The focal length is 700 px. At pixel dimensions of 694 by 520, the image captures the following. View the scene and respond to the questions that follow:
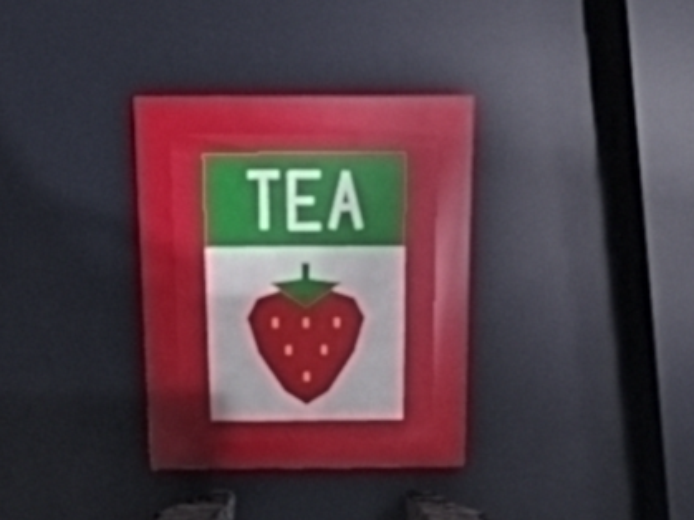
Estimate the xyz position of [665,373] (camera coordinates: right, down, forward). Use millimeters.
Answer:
(61, 21, 137)

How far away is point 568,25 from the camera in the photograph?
131 mm

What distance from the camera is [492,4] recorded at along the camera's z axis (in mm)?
130

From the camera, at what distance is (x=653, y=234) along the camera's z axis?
0.131 m

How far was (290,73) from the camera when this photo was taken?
0.432 feet

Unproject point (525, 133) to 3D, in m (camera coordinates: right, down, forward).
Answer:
(0.035, -0.025, 0.136)

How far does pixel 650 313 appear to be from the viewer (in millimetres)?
136

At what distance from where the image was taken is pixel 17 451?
0.147 meters

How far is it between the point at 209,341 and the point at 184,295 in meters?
0.010

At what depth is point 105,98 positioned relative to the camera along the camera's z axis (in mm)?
131

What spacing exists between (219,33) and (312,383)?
2.76 inches

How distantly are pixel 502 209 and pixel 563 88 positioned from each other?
2.6 cm

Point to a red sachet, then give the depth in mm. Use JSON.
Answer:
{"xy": [260, 325], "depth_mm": 136}

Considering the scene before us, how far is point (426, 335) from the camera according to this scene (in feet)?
0.453
